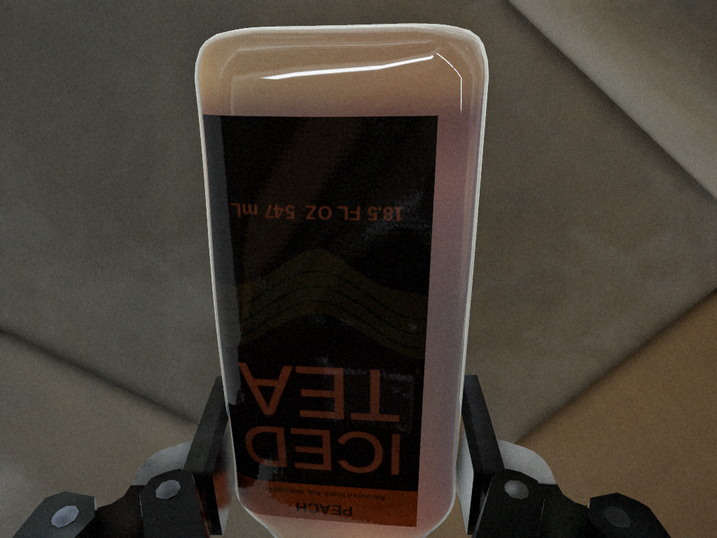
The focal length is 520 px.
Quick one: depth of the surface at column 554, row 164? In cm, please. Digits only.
20.1
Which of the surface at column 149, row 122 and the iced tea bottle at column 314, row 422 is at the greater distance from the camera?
surface at column 149, row 122
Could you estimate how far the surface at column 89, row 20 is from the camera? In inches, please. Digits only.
6.9
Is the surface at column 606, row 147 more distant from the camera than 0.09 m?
Yes.
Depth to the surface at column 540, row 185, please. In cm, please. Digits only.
20.5
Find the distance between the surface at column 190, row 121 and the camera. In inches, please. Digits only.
7.6
